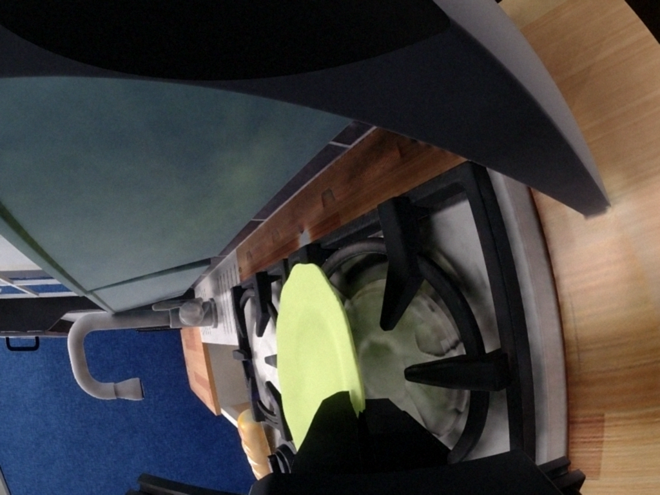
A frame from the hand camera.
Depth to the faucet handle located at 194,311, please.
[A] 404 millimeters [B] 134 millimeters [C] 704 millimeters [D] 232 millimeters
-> A
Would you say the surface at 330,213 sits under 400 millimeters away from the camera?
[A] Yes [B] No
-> A
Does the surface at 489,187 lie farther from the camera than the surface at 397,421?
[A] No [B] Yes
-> B
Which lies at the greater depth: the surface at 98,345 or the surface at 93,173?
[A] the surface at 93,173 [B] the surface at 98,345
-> B
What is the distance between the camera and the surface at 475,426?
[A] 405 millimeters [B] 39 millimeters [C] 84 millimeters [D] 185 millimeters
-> C
